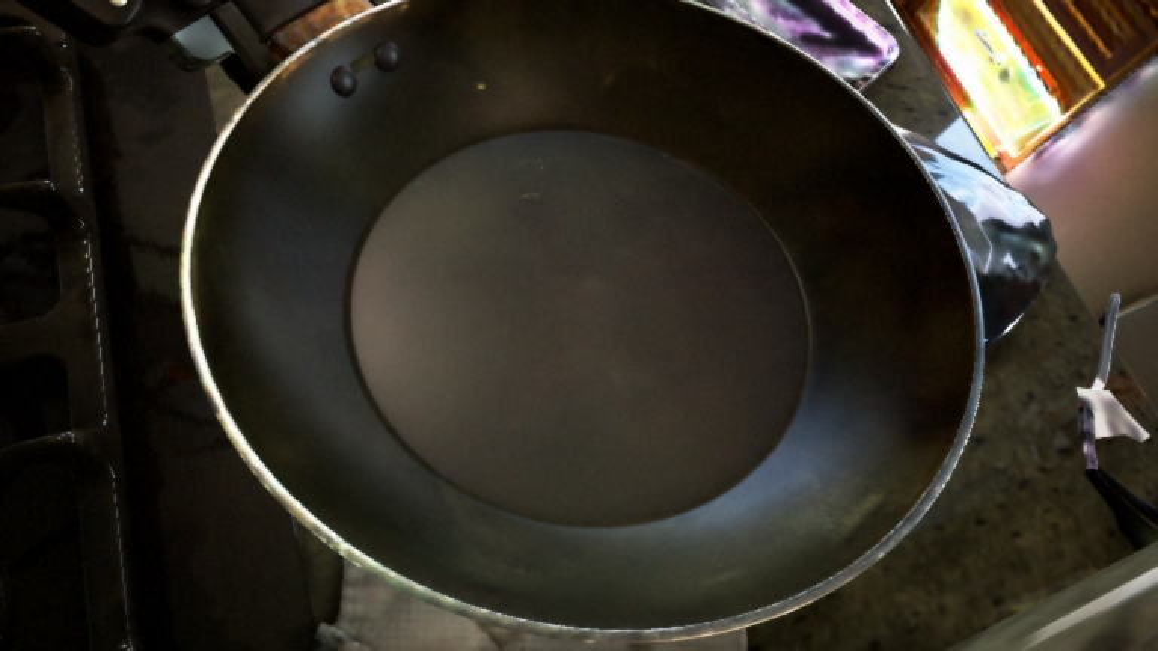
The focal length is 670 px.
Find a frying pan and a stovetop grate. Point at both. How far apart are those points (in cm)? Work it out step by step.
Frying pan: pixel (615, 223), depth: about 22.2 cm
Stovetop grate: pixel (98, 436), depth: about 30.1 cm
Offset across the image: about 24.2 cm
Depth offset = 30.1 - 22.2 = 7.9 cm
Distance = sqrt(offset across the image^2 + depth offset^2) = sqrt(24.2^2 + 7.9^2) = 25.5 cm
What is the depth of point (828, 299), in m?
0.212
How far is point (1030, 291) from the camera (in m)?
0.478
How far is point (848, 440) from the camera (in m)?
0.179
